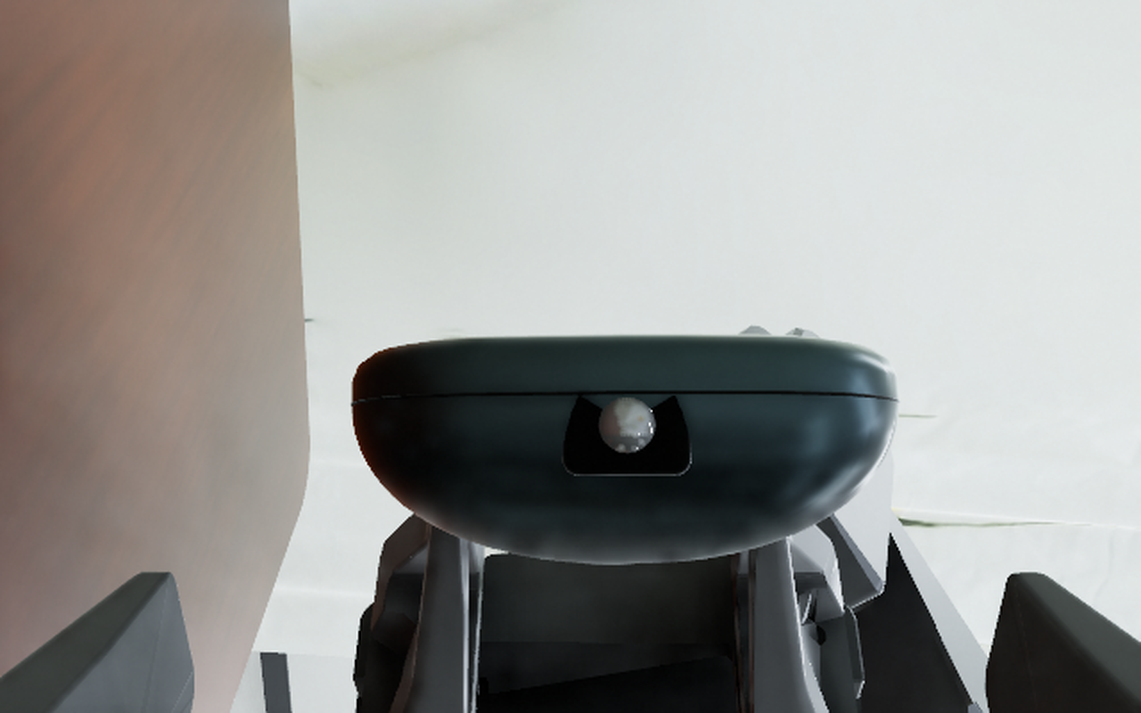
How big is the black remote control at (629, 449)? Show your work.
True span: about 3.9 cm
Edges: (360, 449), (889, 449)
Apparent span = 889 - 360 = 529 px
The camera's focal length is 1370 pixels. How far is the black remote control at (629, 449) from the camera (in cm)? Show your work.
Depth = focal length * true span / apparent span = 1370 * 3.9 / 529 = 10.1 cm
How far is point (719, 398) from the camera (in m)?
0.10
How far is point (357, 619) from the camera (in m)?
0.94
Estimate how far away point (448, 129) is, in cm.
71.2
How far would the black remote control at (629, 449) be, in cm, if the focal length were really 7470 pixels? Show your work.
Depth = focal length * true span / apparent span = 7470 * 3.9 / 529 = 55.1 cm
